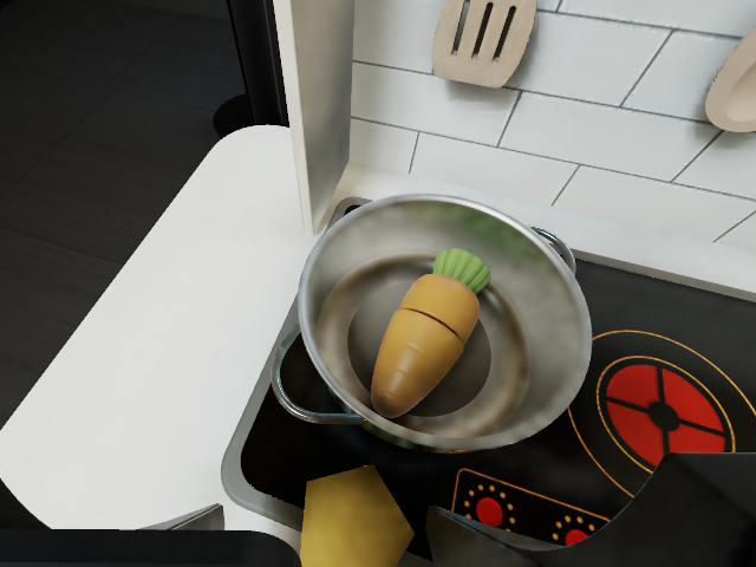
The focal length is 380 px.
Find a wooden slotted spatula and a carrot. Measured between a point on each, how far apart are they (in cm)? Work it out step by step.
Wooden slotted spatula: at (493, 73), depth ≈ 18.5 cm
Carrot: at (412, 359), depth ≈ 16.9 cm
Gap across the image ≈ 14.1 cm
Depth gap = 18.5 − 16.9 = 1.6 cm
Total distance = √(gap across the image² + depth gap²) = √(14.1² + 1.6²) = 14.2 cm
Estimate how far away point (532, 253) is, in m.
0.183
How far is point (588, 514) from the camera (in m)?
0.166
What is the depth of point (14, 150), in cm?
114.1
